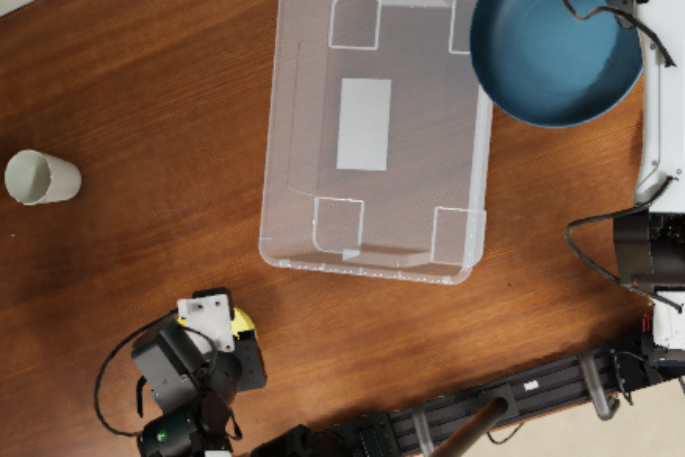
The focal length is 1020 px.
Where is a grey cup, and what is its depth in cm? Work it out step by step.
Location: (24, 174)
Endpoints: (5, 177), (80, 177)
Size in the image = 80 - 5 = 75 px
Real size ≈ 10.1 cm
Depth = focal length * real size / size in the image = 1020 * 10.1 / 75 = 137.4 cm
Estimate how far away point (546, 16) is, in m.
1.144
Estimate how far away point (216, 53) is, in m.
1.438
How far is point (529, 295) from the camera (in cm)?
132.7
